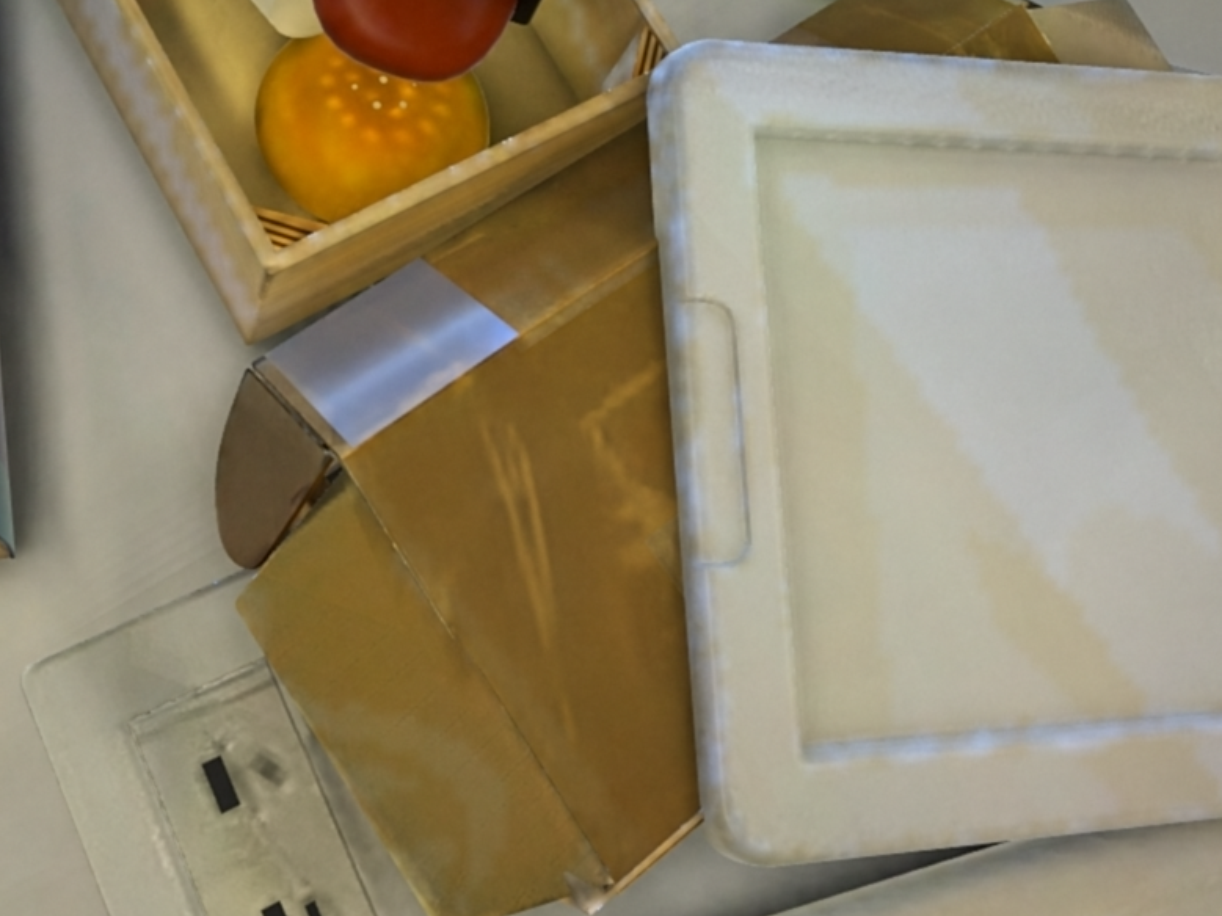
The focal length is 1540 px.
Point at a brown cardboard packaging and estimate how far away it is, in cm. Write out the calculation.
Location: (446, 603)
Edges: (226, 551), (677, 515)
Size in the image = sqrt((677 - 226)**2 + (551 - 515)**2) = 452 px
True size ~ 11.0 cm
Depth = focal length * true size / size in the image = 1540 * 11.0 / 452 = 37.5 cm
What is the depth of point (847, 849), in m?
0.368
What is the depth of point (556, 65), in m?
0.478
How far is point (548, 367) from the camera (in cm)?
38.0
